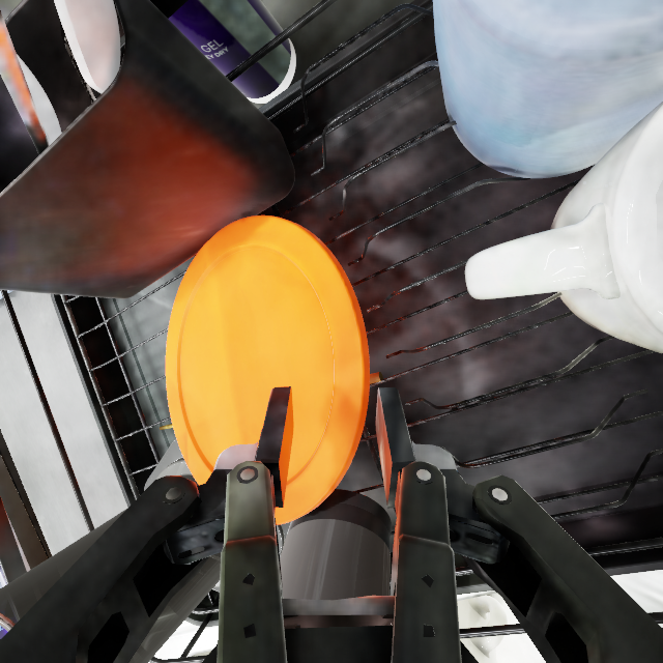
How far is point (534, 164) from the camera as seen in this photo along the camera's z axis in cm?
14.8

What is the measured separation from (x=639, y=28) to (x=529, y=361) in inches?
6.79

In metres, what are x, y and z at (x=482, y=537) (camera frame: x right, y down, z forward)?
(0.039, 0.054, 0.102)

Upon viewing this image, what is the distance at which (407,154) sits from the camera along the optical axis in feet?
0.739

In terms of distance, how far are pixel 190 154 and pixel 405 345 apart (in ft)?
0.496

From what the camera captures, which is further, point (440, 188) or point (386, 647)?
point (440, 188)

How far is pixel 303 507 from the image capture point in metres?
0.175

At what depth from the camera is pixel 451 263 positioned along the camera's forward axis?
0.732ft

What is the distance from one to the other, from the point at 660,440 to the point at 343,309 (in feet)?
0.570

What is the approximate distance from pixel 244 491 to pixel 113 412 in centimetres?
23.8

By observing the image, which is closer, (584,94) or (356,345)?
(584,94)

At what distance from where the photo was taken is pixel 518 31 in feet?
0.234

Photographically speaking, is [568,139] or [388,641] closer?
[388,641]

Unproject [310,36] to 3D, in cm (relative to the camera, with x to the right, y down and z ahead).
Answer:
(-1.4, -19.3, 25.7)

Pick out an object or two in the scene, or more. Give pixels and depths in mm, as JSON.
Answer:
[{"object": "black dish rack", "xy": [76, 333], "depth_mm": 291}]

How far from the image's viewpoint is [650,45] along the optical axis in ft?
0.215

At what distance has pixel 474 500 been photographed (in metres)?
0.104

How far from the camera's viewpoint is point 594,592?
0.081 meters
